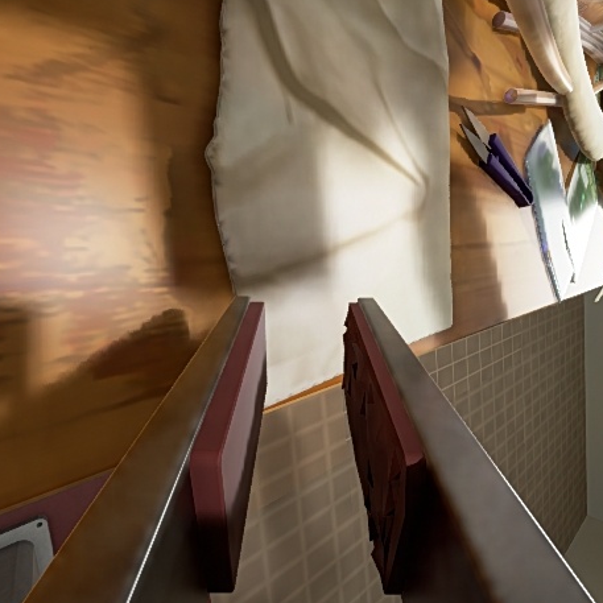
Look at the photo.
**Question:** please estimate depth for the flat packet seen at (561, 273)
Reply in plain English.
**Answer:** Estimated at 31.2 centimeters.

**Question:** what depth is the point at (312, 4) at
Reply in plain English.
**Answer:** 13.2 centimeters, roughly.

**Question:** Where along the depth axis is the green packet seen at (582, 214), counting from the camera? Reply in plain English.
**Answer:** Close to 34.8 centimeters.

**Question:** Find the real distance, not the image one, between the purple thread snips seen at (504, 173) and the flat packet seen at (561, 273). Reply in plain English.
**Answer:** Close to 14.6 centimeters.

